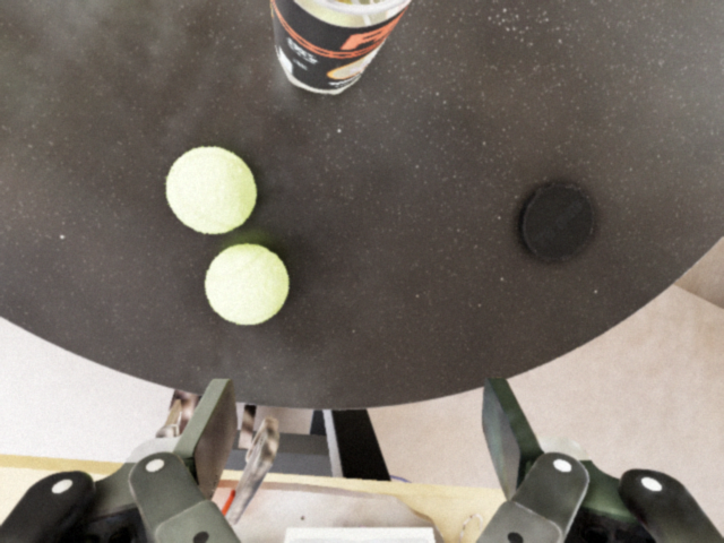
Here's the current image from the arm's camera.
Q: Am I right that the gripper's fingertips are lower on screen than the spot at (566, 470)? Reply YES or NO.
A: NO
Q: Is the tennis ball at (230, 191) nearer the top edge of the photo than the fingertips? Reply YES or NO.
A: YES
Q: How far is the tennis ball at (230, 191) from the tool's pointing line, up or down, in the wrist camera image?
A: Up by 1.6 inches
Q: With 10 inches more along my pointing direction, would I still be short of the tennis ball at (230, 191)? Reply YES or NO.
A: NO
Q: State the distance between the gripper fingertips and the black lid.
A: ~13.7 inches
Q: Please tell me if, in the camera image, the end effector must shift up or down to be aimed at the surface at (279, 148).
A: Up
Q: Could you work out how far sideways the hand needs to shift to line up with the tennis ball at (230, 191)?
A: Left by 3.9 inches
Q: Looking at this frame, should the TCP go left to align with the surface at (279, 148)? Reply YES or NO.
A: YES
